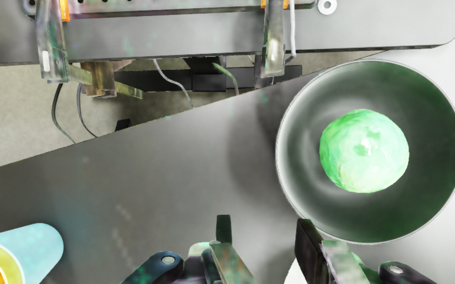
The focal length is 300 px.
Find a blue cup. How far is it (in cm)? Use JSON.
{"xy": [45, 242], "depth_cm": 32.2}
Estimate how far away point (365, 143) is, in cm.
25.8
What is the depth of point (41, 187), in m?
0.355
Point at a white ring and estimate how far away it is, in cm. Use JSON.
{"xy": [333, 6], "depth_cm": 31.2}
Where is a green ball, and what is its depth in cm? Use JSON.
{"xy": [365, 149], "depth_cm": 25.7}
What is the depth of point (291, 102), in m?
0.276
